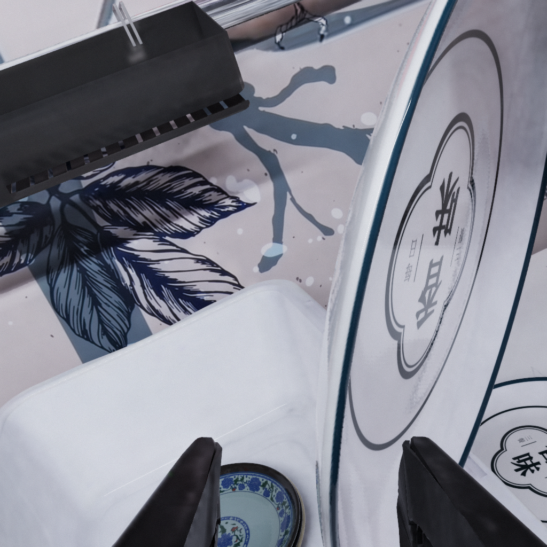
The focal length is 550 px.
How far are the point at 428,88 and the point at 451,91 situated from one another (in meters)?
0.019

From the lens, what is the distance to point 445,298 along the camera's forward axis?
17.9 centimetres

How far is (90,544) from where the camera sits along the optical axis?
51.8 centimetres

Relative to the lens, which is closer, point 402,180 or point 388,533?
point 402,180

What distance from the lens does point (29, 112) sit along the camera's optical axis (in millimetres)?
378

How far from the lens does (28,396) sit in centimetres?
52.1

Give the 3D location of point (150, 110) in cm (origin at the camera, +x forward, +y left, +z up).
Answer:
(40.2, 9.0, 12.0)

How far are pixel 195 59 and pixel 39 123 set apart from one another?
0.119 m

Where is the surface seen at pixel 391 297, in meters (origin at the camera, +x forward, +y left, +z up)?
(0.133, -0.029, -0.006)

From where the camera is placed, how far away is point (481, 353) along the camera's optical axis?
22.0 centimetres

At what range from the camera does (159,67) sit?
0.392 meters

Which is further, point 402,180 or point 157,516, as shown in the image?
point 402,180

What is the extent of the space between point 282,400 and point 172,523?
1.798ft

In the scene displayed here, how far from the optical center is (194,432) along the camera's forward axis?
58.1 cm

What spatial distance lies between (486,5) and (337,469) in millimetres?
114

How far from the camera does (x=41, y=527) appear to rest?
0.460m

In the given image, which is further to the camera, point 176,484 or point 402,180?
point 402,180
